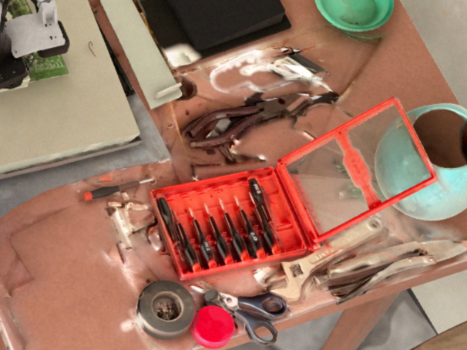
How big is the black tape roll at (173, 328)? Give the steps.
Physical size ≈ 8.0 cm
Opposite edges: (151, 336), (178, 283)
Size in the image = √((178 − 151)² + (336 − 283)²) = 59 px
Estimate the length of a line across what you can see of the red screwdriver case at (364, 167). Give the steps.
Physical size ≈ 20.1 cm
Opposite edges: (291, 208), (418, 138)
Size in the image = √((418 − 291)² + (208 − 138)²) = 145 px
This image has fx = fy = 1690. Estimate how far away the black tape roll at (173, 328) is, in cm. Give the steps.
Distance from the camera = focal length × physical size / size in the image = 1690 × 8.0 / 59 = 229.2 cm
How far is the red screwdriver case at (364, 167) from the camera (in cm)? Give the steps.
Distance from the camera = focal length × physical size / size in the image = 1690 × 20.1 / 145 = 234.3 cm
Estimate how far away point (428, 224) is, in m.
2.384
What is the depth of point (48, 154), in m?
2.280
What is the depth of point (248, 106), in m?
2.421
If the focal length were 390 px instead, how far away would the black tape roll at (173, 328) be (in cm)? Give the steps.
Distance from the camera = focal length × physical size / size in the image = 390 × 8.0 / 59 = 52.9 cm
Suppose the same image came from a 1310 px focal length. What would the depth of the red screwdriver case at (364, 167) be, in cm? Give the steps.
Distance from the camera = focal length × physical size / size in the image = 1310 × 20.1 / 145 = 181.6 cm
